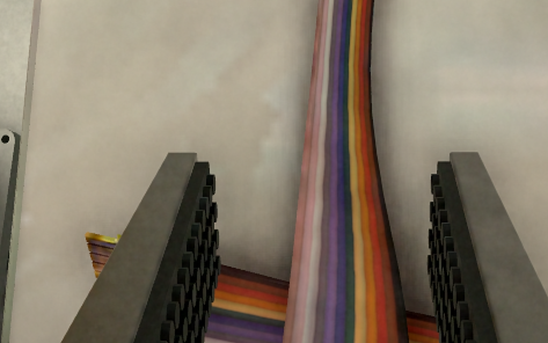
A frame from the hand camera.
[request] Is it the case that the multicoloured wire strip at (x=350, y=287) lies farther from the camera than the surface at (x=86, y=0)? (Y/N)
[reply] N
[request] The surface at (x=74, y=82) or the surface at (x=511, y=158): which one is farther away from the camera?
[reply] The surface at (x=74, y=82)
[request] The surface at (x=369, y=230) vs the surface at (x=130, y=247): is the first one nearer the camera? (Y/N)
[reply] N
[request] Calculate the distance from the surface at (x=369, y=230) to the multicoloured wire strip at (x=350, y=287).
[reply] About 11 millimeters
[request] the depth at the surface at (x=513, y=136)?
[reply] About 175 millimeters
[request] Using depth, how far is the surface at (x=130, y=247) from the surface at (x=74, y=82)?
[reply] About 92 millimeters
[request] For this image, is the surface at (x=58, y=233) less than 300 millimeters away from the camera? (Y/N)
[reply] Y
